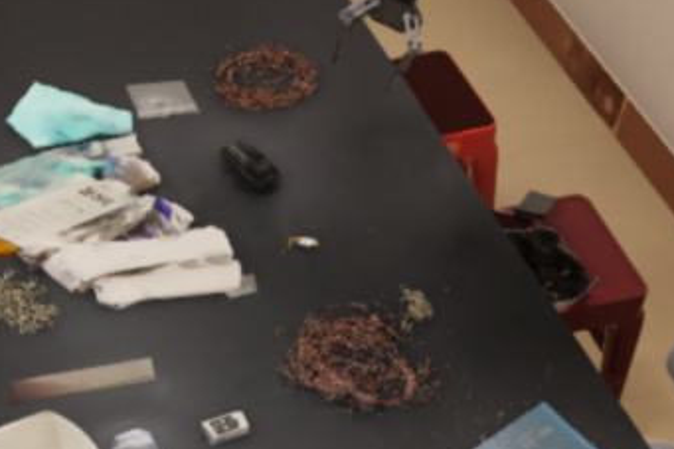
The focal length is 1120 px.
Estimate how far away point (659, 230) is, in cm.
279.9
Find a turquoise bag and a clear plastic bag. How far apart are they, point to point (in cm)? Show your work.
Turquoise bag: at (74, 117), depth ≈ 192.7 cm
Clear plastic bag: at (147, 99), depth ≈ 195.7 cm
Difference in the image plane ≈ 13.1 cm
Depth difference = 195.7 - 192.7 = 3.0 cm
Distance = sqrt(difference in the image plane^2 + depth difference^2) = sqrt(13.1^2 + 3.0^2) = 13.4 cm
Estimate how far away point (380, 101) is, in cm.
195.1
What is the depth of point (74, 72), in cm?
201.6
